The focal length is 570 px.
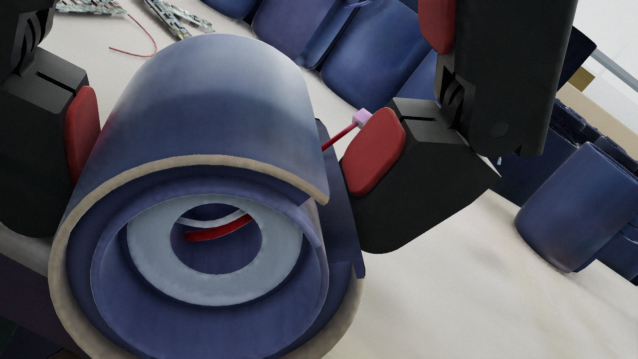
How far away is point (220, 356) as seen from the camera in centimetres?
18.1

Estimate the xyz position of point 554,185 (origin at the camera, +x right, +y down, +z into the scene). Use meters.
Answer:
(0.239, 0.006, 0.580)

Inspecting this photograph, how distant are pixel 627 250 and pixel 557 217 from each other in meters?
0.239

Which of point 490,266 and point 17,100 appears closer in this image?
point 17,100

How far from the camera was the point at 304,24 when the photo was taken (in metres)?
0.586

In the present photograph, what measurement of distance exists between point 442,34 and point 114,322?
131 millimetres

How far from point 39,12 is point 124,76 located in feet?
0.545

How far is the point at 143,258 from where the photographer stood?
7.15 inches

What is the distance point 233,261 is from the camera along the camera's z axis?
0.196 meters

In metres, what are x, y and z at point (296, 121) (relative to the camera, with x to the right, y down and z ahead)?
(-0.007, -0.018, 0.173)

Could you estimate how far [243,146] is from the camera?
0.476 feet

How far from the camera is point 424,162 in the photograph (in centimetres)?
19.4

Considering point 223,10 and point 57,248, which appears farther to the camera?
point 223,10

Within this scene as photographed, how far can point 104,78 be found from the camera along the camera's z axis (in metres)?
0.332

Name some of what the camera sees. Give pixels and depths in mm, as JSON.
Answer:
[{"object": "green circuit board", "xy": [177, 32], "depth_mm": 446}]

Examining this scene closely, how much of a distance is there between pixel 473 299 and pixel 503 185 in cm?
36.1

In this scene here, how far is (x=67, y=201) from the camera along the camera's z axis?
7.34 inches

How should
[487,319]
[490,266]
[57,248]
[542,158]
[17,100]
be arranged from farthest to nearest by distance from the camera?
1. [542,158]
2. [490,266]
3. [487,319]
4. [17,100]
5. [57,248]
